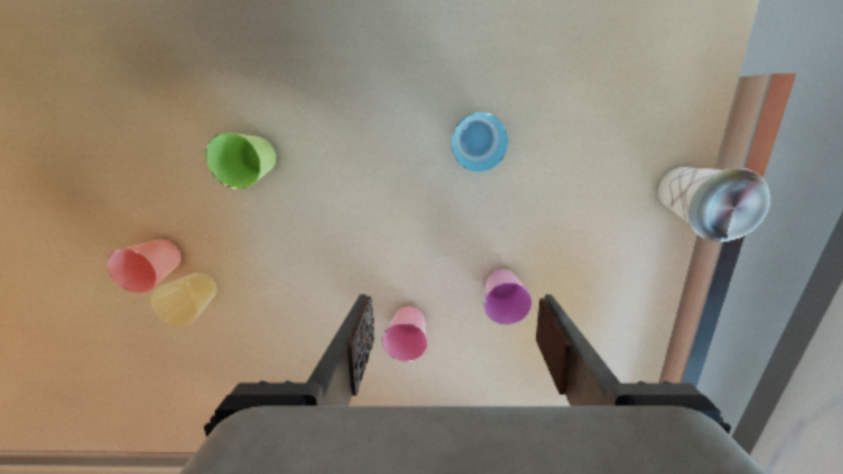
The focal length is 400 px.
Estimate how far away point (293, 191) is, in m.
0.65
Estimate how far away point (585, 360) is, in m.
0.15
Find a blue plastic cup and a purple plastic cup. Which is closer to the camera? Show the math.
Blue plastic cup: pixel (476, 153), depth ≈ 57.8 cm
Purple plastic cup: pixel (508, 307), depth ≈ 67.8 cm
Comparison: 57.8 < 67.8
Closer to the camera: blue plastic cup
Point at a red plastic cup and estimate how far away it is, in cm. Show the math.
Position in the image: (150, 267)
Edge pixels: (139, 245), (151, 289)
Size in pixels = √((151 − 139)² + (289 − 245)²) = 46 px
True size ≈ 7.6 cm
Depth = focal length × true size ÷ size in pixels = 400 × 7.6 ÷ 46 = 66.1 cm
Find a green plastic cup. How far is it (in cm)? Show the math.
Position in the image: (243, 158)
Edge pixels: (240, 134), (240, 188)
Size in pixels = 188 − 134 = 54 px
True size ≈ 8.3 cm
Depth = focal length × true size ÷ size in pixels = 400 × 8.3 ÷ 54 = 61.5 cm
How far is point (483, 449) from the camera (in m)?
0.09
